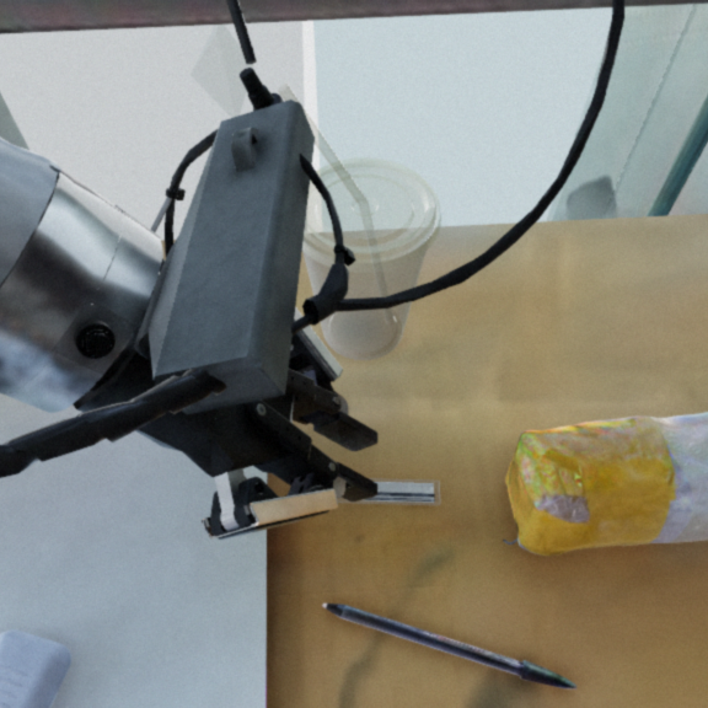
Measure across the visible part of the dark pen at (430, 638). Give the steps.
Actual size ≈ 14.4 cm
Edges: (324, 603), (576, 687)
Apparent size = √((576 - 324)² + (687 - 603)²) = 266 px
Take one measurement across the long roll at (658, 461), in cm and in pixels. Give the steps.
Actual size ≈ 7.4 cm
Edges: (653, 416), (667, 543)
Apparent size = √((667 - 653)² + (543 - 416)²) = 128 px
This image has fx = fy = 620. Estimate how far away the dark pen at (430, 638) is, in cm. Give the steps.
Distance from the camera = focal length · actual size / apparent size = 620 · 14.4 / 266 = 33.6 cm
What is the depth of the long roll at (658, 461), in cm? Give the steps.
Distance from the camera = focal length · actual size / apparent size = 620 · 7.4 / 128 = 35.8 cm
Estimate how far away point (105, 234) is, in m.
0.227
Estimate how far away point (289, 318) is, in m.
0.209
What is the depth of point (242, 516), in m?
0.274
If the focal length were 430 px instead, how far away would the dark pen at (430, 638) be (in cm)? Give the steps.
Distance from the camera = focal length · actual size / apparent size = 430 · 14.4 / 266 = 23.3 cm
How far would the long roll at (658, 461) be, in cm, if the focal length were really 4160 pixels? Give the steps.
Distance from the camera = focal length · actual size / apparent size = 4160 · 7.4 / 128 = 240.5 cm
